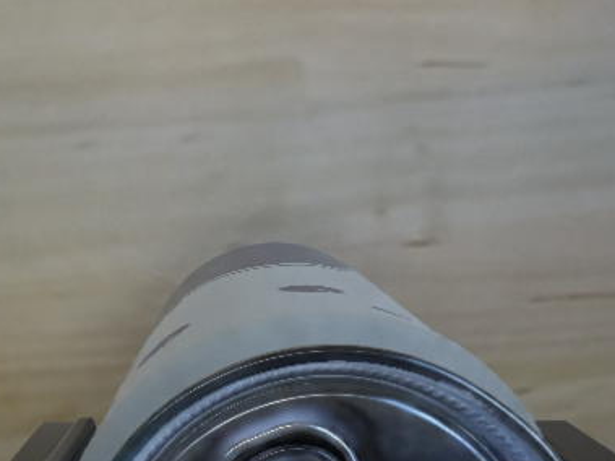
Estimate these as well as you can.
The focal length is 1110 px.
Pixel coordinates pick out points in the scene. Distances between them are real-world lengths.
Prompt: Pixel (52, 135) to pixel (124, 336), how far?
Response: 47 mm

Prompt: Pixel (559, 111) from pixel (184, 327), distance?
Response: 142 mm

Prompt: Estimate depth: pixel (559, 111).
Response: 249 mm

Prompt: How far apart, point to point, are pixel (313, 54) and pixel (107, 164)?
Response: 51 mm

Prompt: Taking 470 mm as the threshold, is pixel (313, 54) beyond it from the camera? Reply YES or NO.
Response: NO

